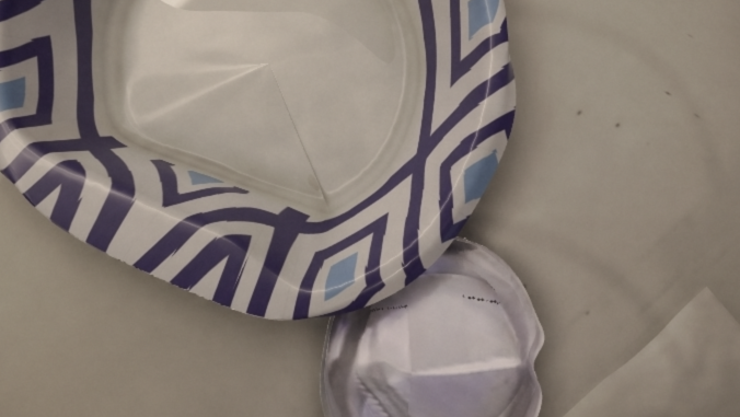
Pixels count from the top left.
Question: What distance separates the crumpled whitish container seen at (490, 393) from the camera, in inches?
Answer: 9.9 inches

Question: Can you tell how far the paper bowl seen at (73, 4) is from the camera, in inches?
Answer: 9.1 inches

Question: Camera-to-spot at pixel (721, 25) range, in inches?
Answer: 10.1 inches

Question: Please report the distance between the lens and the spot at pixel (30, 42). (Unit: inches)
Answer: 8.7 inches

Question: Say the depth of the spot at pixel (127, 187). (Unit: inches)
Answer: 8.6 inches

Question: How much more distant than the spot at pixel (7, 7) is the spot at pixel (64, 288), in inches?
Answer: 1.7 inches

